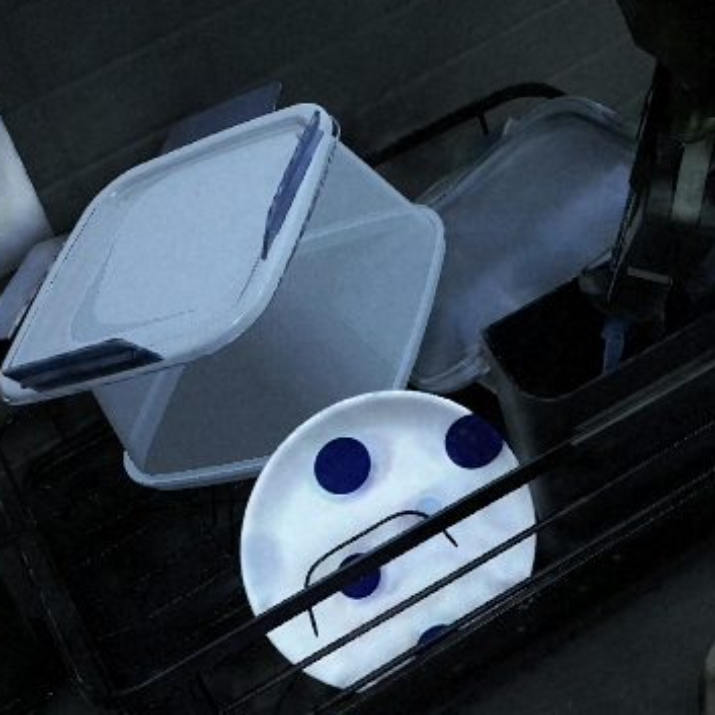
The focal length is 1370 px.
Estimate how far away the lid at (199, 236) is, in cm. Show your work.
True size ≈ 20.7 cm
Opposite edges: (8, 402), (335, 119)
Apparent size = √((335 - 8)² + (402 - 119)²) = 432 px
Depth = focal length × true size / apparent size = 1370 × 20.7 / 432 = 65.6 cm
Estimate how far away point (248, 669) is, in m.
0.673
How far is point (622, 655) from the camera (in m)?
0.636
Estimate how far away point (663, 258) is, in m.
0.484
